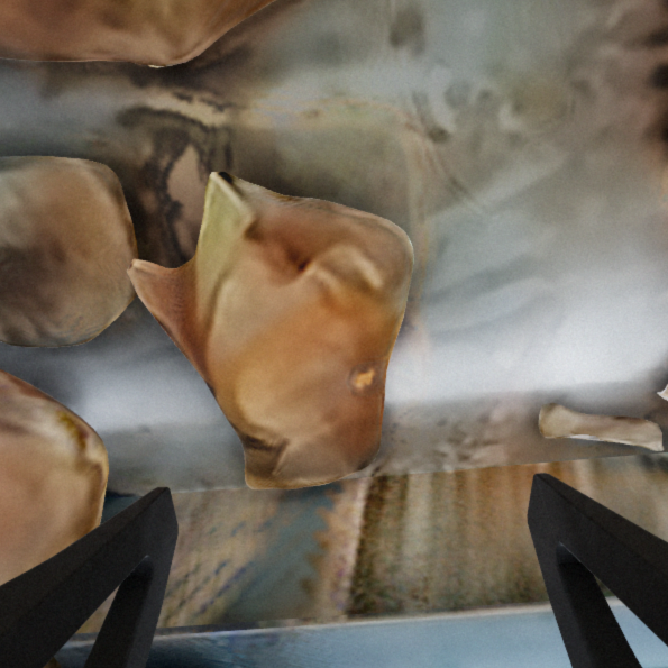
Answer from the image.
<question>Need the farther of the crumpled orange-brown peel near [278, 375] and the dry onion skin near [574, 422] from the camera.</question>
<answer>The dry onion skin.</answer>
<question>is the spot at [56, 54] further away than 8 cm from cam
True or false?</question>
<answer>True.</answer>
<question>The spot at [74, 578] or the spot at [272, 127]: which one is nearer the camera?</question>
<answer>The spot at [74, 578].</answer>
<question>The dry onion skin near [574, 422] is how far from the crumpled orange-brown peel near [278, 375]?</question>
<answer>Roughly 11.6 cm.</answer>
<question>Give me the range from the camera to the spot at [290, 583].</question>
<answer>Roughly 16.5 cm.</answer>
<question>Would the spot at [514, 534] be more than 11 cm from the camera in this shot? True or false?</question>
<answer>True.</answer>
